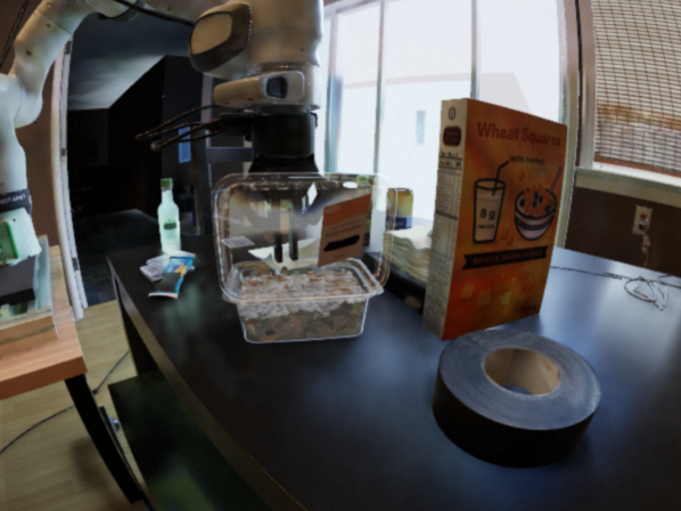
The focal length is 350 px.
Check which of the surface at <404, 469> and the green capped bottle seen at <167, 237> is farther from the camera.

The green capped bottle seen at <167, 237> is the more distant one.

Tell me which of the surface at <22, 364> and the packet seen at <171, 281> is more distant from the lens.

The packet seen at <171, 281>, it's more distant.

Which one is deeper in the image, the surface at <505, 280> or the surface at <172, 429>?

The farther one is the surface at <172, 429>.

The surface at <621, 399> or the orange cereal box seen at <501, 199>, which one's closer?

That's the surface at <621, 399>.

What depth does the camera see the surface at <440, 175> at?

It's roughly 38.1 cm from the lens.

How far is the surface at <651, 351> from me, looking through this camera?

Somewhere near 32.6 cm.

